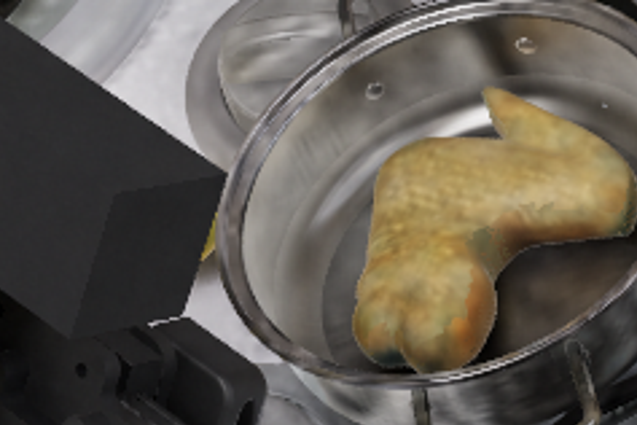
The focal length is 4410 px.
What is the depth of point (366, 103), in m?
0.890
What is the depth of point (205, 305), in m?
0.893
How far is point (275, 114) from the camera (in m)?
0.878
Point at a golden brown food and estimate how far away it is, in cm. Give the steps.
Position in the image: (444, 251)
Edge pixels: (352, 320), (588, 131)
Size in pixels = √((588 - 352)² + (320 - 131)²) = 302 px
True size ≈ 6.2 cm
Depth = focal length × true size / size in pixels = 4410 × 6.2 / 302 = 90.5 cm
